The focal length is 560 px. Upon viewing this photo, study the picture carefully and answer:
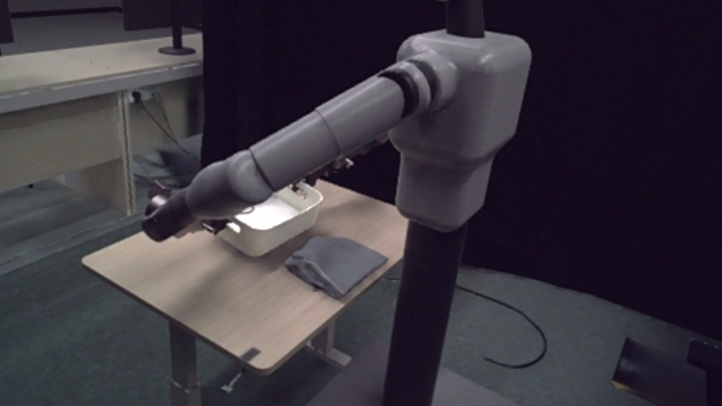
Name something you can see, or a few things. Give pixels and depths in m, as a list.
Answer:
- folded grey sweatpants (357,262): 1.408 m

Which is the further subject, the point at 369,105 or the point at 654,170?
the point at 654,170

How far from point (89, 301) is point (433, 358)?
4.879ft

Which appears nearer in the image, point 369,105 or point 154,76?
point 369,105

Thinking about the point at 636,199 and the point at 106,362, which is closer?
the point at 106,362

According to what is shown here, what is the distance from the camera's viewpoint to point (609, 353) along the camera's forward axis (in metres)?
2.20

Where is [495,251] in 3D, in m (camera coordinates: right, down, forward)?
(0.617, 0.222, 2.578)

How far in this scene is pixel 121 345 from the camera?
1.96 metres

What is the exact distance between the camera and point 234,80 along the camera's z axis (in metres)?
2.80

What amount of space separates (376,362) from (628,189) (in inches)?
52.94

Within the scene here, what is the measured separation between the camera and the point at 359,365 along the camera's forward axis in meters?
1.63

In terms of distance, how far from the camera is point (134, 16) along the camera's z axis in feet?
8.90

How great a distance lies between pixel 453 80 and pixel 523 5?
1.38 meters

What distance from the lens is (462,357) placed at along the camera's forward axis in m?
2.09

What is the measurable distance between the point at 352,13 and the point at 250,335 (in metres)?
1.73

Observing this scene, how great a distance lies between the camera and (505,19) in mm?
2158

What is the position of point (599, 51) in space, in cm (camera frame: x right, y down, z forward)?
(91.1, -58.3, 214.4)

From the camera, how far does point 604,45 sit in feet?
6.98
